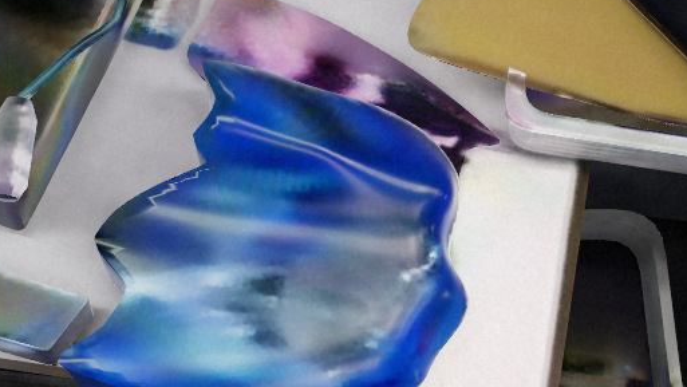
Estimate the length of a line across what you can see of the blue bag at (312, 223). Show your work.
True span ≈ 35.4 cm
Opposite edges: (103, 223), (456, 223)
Span in the image = 456 - 103 = 353 px
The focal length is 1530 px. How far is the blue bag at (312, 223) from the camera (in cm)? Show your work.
Distance from the camera = focal length * true span / span in the image = 1530 * 35.4 / 353 = 153.4 cm
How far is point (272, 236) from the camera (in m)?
1.522
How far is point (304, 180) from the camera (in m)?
1.519
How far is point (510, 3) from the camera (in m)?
1.580
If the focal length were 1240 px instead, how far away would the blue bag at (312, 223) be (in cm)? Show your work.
Distance from the camera = focal length * true span / span in the image = 1240 * 35.4 / 353 = 124.4 cm
